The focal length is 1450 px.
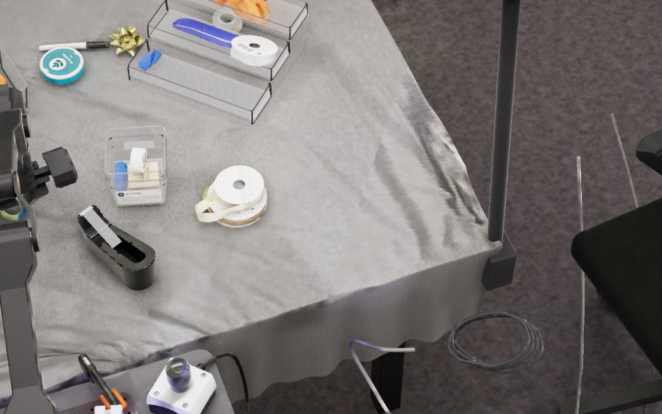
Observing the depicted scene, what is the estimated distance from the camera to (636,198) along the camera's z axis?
3.367 metres

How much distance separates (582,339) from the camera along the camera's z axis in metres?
2.934

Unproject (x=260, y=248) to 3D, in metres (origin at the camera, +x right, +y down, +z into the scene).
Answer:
(-0.115, 0.068, 2.382)

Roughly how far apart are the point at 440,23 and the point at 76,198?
1523 mm

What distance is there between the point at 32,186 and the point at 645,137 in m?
1.138

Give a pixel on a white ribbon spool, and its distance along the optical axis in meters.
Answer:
(226, 185), 2.409 meters

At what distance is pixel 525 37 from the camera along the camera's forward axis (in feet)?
12.087

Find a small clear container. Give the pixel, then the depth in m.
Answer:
[143,188], 2.387 m

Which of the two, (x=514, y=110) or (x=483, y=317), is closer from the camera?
(x=483, y=317)

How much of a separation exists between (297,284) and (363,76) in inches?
18.56

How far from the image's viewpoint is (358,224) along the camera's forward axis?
241.2 centimetres

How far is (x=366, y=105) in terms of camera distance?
2.575m

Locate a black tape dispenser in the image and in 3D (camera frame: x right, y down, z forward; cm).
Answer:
(130, 262), at (-31.5, 8.8, 228.7)

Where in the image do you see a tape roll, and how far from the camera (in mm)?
(136, 153), 2388 mm

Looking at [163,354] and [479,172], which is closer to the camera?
[163,354]

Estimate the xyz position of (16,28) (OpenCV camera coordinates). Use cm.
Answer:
(-58.3, -33.0, 268.9)

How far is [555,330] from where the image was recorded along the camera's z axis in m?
3.143

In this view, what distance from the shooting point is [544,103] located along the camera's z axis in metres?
3.546

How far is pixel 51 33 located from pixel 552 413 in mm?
1246

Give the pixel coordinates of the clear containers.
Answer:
(234,92)

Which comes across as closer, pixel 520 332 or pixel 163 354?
pixel 163 354

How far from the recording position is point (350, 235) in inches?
94.43
